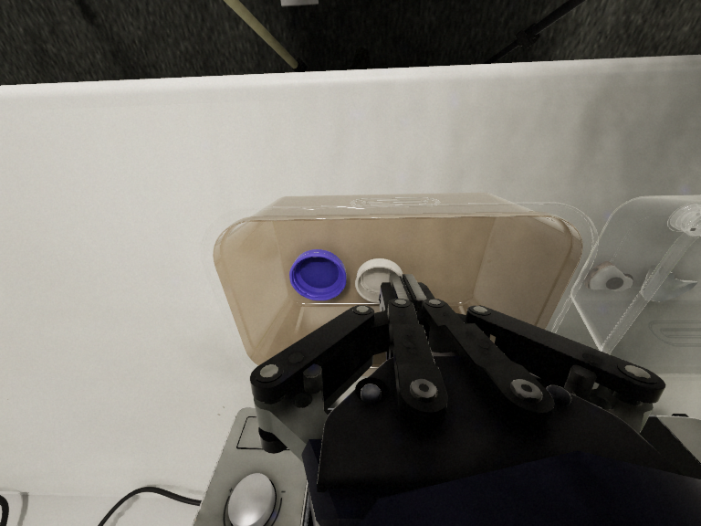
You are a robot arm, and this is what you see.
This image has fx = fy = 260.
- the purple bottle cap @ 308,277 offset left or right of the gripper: Left by 6.2 centimetres
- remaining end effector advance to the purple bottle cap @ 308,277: 2.4 centimetres
